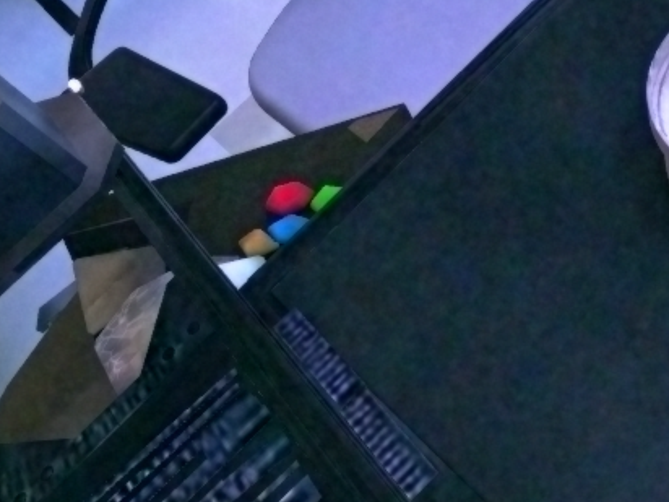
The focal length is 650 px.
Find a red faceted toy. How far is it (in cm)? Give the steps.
Position in the image: (293, 197)
Edge pixels: (279, 216), (300, 182)
Apparent size = √((300 - 279)² + (216 - 182)²) = 40 px
True size ≈ 3.2 cm
Depth = focal length · true size / apparent size = 650 · 3.2 / 40 = 52.0 cm
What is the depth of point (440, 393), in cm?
29.8
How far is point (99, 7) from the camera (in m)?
0.806
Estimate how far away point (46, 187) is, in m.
0.418
